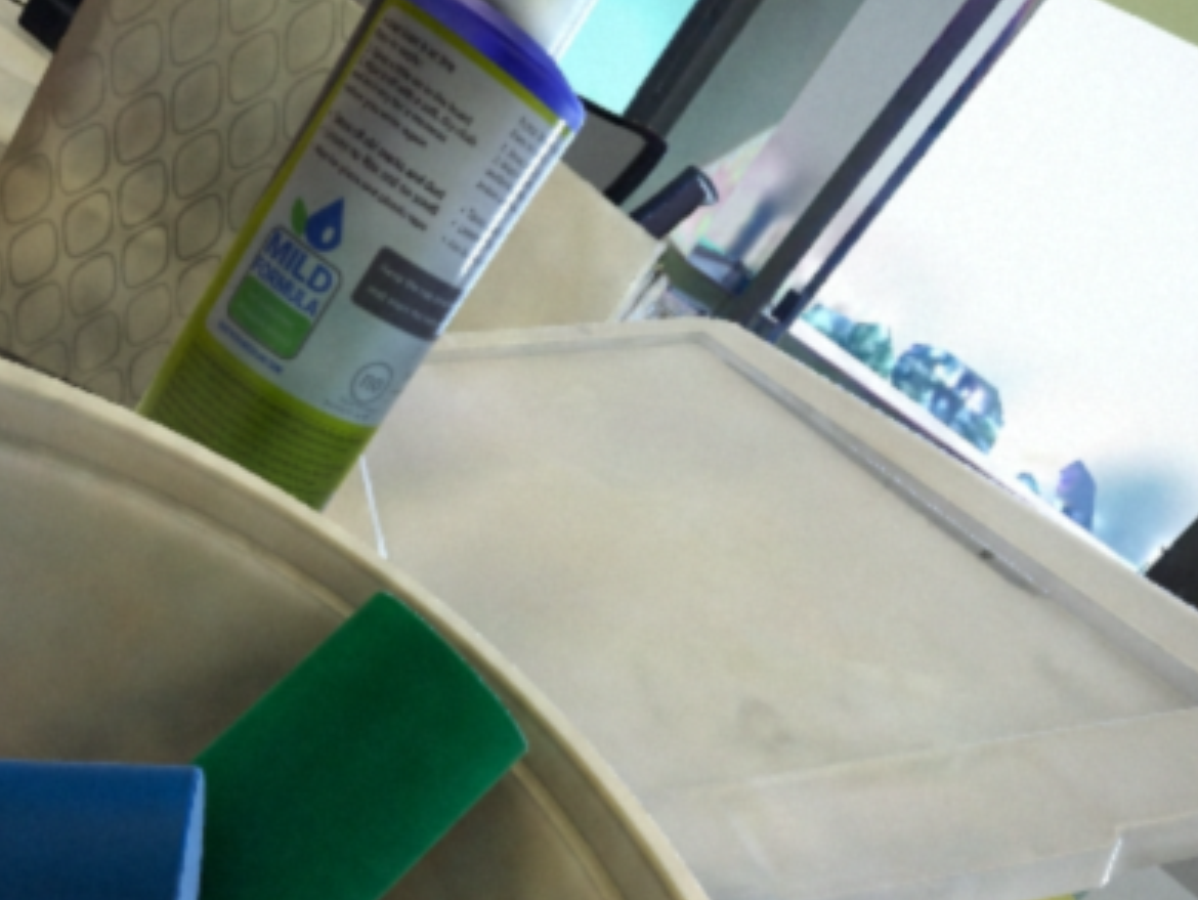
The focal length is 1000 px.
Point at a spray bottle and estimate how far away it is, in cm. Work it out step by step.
Pixel: (299, 348)
Edge pixels: (290, 141), (492, 257)
Apparent span = √((492 - 290)² + (257 - 141)²) = 233 px
Actual span ≈ 4.8 cm
Depth = focal length · actual span / apparent span = 1000 · 4.8 / 233 = 20.6 cm
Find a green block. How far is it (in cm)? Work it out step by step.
Pixel: (330, 751)
Edge pixels: (218, 735), (380, 898)
Apparent span = √((380 - 218)² + (898 - 735)²) = 230 px
Actual span ≈ 2.8 cm
Depth = focal length · actual span / apparent span = 1000 · 2.8 / 230 = 12.2 cm
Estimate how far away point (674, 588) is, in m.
0.256
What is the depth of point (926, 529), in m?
0.282
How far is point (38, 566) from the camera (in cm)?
13.8
